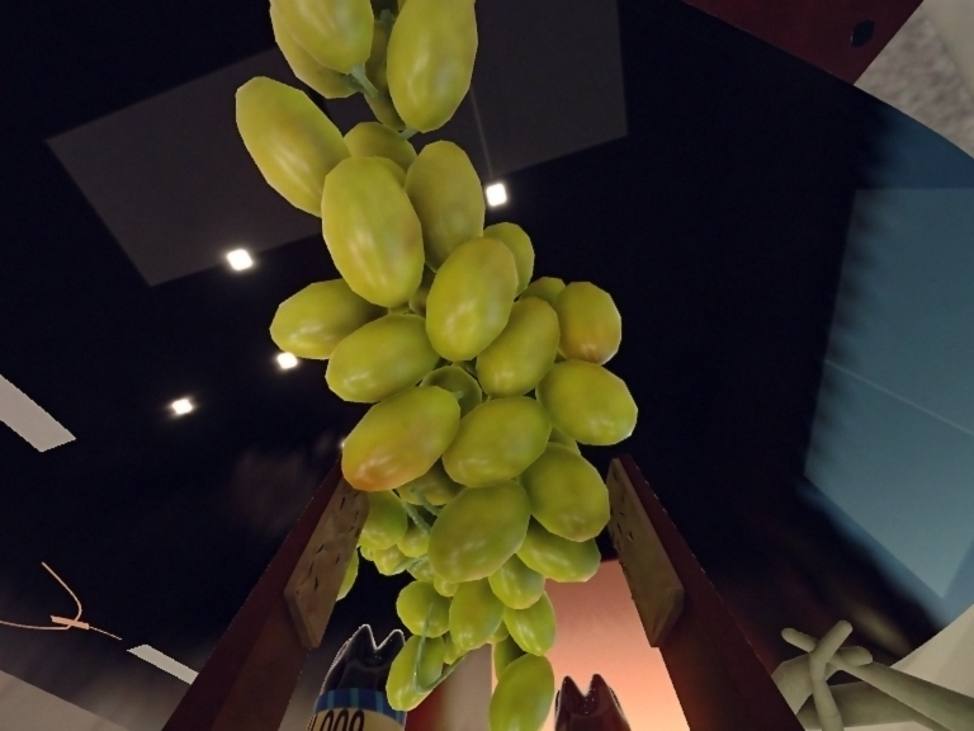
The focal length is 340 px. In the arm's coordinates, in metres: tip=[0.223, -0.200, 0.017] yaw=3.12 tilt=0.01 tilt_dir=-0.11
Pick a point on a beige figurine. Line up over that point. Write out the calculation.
Beige figurine: pixel (828, 704)
Spot straight below the gripper: (485, 473)
Gap right in the image ~ 0.247 m
Gap up in the image ~ -0.252 m
Image right, in the arm's axes = (cos(yaw), sin(yaw)) = (cos(3.12), sin(3.12)) = (-1.000, 0.022)
Image up, in the arm's axes = (-sin(yaw), cos(yaw)) = (-0.022, -1.000)
Move = gap right * image right + gap up * image up = 0.247 * (-1.000, 0.022) + (-0.252) * (-0.022, -1.000) = (-0.241, 0.257) m
Goal = tip + move = (0.223, -0.200) + (-0.241, 0.257) = (-0.018, 0.057) m
Distance to move = sqrt((-0.241)**2 + 0.257**2) = 0.352 m
Lined up before the move (within 0.02 m)? 0.352 >= 0.02, so no
